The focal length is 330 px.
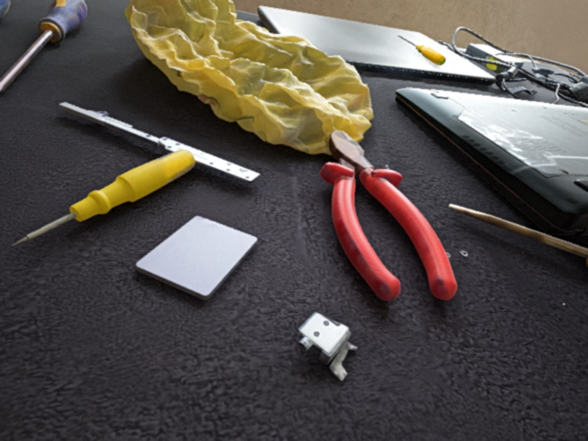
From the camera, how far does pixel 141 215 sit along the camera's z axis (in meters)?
0.173

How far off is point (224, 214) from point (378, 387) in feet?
0.372

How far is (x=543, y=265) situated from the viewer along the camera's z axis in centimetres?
20.9

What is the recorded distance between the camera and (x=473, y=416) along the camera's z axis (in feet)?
0.418

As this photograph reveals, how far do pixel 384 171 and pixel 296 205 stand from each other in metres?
0.066

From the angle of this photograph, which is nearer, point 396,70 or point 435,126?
point 435,126

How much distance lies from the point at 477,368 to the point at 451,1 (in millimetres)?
1312

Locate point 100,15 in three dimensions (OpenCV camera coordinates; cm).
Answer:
(-24.2, -25.7, 41.9)

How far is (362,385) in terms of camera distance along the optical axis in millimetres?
128

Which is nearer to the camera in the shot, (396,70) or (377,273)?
(377,273)

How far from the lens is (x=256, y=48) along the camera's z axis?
339mm

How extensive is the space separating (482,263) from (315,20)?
0.518 metres

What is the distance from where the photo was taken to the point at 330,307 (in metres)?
0.153

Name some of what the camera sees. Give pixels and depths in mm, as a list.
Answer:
- laptop (549,199): 227 mm
- thin light grey square (183,259): 152 mm
- yellow screwdriver (128,184): 168 mm
- small metal bracket (329,336): 133 mm
- red handled cutters (346,148): 248 mm
- crumpled yellow bag (304,111): 253 mm

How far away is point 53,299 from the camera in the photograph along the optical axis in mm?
130

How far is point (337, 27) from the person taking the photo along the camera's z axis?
0.560 m

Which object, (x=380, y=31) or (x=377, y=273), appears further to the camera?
(x=380, y=31)

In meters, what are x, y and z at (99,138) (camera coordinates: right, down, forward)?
(-0.126, -0.053, 0.217)
